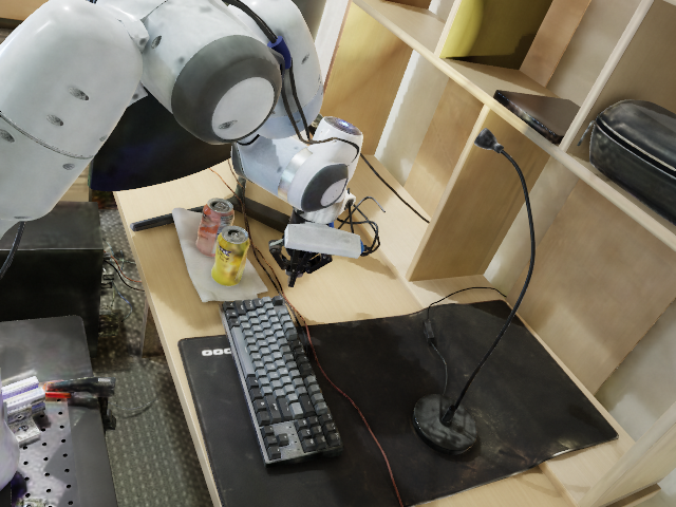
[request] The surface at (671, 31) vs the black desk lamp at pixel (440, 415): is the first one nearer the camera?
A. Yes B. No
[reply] A
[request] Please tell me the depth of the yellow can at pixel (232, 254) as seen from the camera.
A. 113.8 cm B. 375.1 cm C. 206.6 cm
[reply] A
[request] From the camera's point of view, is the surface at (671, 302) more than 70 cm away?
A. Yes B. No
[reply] A
